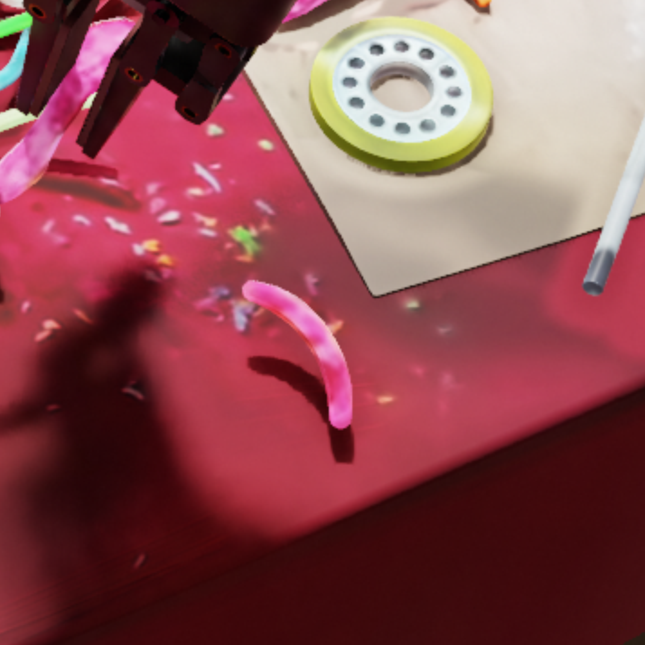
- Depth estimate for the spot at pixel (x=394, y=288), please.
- 100.0 centimetres
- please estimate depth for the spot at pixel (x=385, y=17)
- 107.1 centimetres
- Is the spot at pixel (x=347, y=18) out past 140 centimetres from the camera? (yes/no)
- no
